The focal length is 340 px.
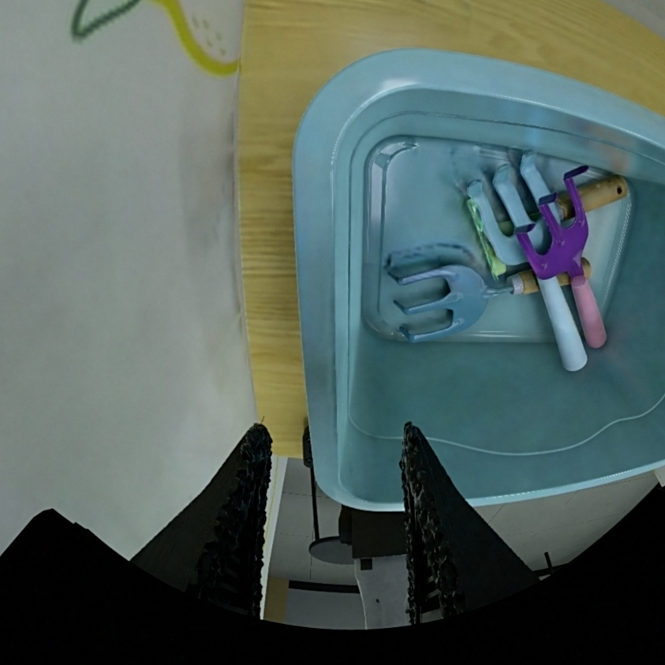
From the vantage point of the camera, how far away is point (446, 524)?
6.6cm

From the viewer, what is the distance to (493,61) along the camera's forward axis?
0.074m

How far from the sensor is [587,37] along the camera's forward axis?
0.158 m

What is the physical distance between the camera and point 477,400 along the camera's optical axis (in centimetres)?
25.6

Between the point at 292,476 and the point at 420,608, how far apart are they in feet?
5.784

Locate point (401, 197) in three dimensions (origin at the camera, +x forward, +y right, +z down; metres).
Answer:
(0.258, 0.054, -0.109)

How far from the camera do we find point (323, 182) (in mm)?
99

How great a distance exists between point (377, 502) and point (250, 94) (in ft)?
1.016

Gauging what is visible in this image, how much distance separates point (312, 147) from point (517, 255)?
22.2 cm

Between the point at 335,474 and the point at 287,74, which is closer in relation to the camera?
the point at 335,474

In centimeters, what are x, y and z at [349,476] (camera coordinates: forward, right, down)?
(19.5, 1.0, 8.7)

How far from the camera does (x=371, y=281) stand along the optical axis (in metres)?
0.301

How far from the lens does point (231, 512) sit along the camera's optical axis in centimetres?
7.5

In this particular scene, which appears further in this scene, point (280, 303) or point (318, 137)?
point (280, 303)

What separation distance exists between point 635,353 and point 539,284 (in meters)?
0.140

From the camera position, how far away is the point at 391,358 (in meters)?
0.303

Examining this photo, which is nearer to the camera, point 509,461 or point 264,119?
point 509,461
